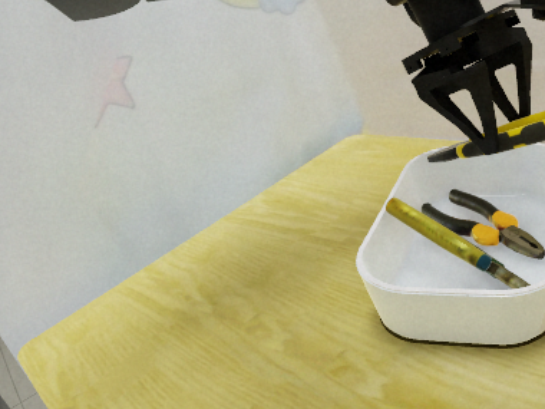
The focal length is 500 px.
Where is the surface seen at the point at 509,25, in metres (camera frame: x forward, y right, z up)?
(0.383, 0.209, 0.154)

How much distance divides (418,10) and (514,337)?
265 millimetres

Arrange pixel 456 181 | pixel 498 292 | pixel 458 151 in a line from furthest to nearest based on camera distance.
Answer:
pixel 456 181, pixel 458 151, pixel 498 292

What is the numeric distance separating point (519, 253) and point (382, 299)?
148mm

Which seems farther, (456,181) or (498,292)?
(456,181)

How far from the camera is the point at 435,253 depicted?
0.445 metres

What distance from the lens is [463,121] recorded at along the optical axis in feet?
1.262

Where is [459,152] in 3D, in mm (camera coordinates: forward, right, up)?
(424, 168, 45)

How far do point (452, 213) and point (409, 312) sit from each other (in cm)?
19.8

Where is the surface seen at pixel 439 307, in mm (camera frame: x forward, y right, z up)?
(320, 113, -71)

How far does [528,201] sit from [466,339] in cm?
21.2

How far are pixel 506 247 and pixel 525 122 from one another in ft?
0.373

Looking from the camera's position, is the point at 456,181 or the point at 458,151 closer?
the point at 458,151

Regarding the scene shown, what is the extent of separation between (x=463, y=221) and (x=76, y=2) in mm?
398

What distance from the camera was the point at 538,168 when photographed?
46.2cm

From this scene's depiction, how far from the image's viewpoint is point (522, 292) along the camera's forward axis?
0.934ft

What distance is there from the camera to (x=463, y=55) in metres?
0.401

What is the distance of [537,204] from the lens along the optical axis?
46.1cm

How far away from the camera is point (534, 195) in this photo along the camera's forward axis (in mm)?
473

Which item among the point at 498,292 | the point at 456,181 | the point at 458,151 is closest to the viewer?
the point at 498,292

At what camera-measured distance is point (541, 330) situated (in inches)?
12.28

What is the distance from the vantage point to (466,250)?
359mm
